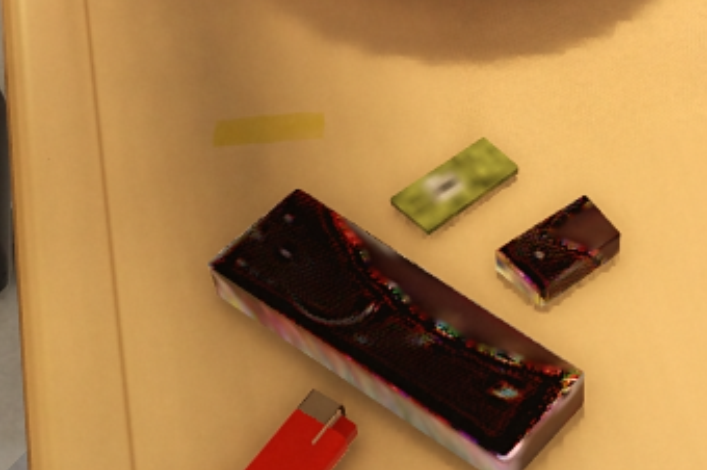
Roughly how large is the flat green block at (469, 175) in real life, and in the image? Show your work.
True size ≈ 5.2 cm
Endpoints: (407, 218), (503, 153)
Size in pixels = √((503 - 407)² + (218 - 153)²) = 116 px
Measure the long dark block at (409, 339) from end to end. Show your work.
True size ≈ 15.3 cm
Endpoints: (246, 230), (555, 436)
Size in pixels = √((555 - 246)² + (436 - 230)²) = 371 px
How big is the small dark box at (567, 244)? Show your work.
True size ≈ 4.8 cm
Endpoints: (513, 282), (606, 217)
Size in pixels = √((606 - 513)² + (282 - 217)²) = 113 px
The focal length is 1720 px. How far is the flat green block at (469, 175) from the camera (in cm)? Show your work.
Distance from the camera = focal length × true size / size in pixels = 1720 × 5.2 / 116 = 77.1 cm
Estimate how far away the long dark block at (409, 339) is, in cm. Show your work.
Distance from the camera = focal length × true size / size in pixels = 1720 × 15.3 / 371 = 70.9 cm
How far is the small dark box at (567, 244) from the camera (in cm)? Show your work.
Distance from the camera = focal length × true size / size in pixels = 1720 × 4.8 / 113 = 73.1 cm
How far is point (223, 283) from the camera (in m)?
0.692
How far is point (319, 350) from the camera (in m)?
0.675
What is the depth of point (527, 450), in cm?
64.5
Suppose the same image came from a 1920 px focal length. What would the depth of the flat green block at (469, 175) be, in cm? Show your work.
Distance from the camera = focal length × true size / size in pixels = 1920 × 5.2 / 116 = 86.1 cm
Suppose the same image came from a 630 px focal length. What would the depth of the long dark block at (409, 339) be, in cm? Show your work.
Distance from the camera = focal length × true size / size in pixels = 630 × 15.3 / 371 = 26.0 cm
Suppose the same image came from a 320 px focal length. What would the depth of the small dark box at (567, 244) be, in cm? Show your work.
Distance from the camera = focal length × true size / size in pixels = 320 × 4.8 / 113 = 13.6 cm
